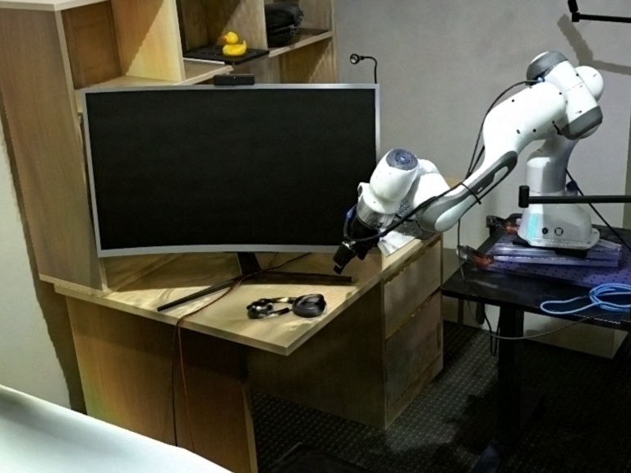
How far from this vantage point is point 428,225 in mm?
2000

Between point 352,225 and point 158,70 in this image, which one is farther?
point 158,70

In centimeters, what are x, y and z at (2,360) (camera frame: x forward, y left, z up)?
(254.7, 86.4, -34.2)

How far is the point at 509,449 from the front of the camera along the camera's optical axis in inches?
109.91

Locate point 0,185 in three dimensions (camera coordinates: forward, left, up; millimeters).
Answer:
(2441, 834, 134)

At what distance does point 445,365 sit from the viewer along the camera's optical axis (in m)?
3.44

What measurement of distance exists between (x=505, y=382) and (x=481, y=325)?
94.8 cm

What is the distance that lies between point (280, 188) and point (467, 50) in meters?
1.31

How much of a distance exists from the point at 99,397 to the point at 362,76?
164.4cm

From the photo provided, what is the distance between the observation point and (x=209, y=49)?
2.87 m

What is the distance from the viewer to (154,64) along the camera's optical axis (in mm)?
2572

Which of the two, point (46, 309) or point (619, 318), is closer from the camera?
point (619, 318)

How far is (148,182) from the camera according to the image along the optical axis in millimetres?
2294

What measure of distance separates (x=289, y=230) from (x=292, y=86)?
365 millimetres

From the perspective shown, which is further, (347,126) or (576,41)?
(576,41)

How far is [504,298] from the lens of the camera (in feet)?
7.69

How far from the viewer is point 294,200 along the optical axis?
2.29 meters

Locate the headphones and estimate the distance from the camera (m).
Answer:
[314, 306], 2.242 m

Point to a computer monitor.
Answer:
[255, 183]
